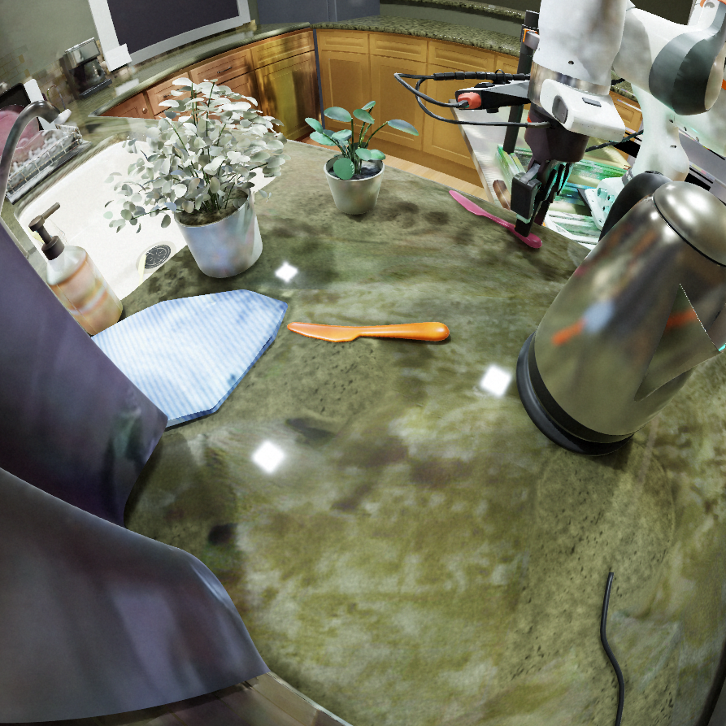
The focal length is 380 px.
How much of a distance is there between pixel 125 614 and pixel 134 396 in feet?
0.63

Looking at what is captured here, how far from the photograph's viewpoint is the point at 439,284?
17.09 inches

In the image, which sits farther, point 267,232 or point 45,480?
point 267,232

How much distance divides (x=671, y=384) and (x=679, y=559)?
205mm

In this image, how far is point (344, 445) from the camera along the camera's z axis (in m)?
0.34

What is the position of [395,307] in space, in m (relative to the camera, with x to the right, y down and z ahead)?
(0.036, -0.062, 0.417)

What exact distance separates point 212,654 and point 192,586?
0.05 m

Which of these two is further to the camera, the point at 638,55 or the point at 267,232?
the point at 267,232

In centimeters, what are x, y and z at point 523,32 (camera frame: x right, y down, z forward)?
(27.4, -54.4, 41.3)

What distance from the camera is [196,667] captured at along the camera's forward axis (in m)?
0.13

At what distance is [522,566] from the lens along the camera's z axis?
0.891ft

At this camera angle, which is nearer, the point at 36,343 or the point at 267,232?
the point at 36,343

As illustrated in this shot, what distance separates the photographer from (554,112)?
0.910ft

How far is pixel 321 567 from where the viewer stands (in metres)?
0.28

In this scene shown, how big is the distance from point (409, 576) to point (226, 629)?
152mm

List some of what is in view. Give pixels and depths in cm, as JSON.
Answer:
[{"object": "large pale plant", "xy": [238, 245], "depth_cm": 41.5}, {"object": "dish rack", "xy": [24, 163], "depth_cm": 70.2}, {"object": "green plant", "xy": [354, 182], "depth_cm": 44.7}, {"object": "orange plastic knife", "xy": [353, 332], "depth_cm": 39.5}, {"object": "silver electric kettle", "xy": [591, 341], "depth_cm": 24.6}, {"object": "pink plastic knife", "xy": [474, 209], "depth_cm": 51.0}]

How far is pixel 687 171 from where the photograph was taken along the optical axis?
0.46 metres

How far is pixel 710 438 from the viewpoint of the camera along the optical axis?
12.36 inches
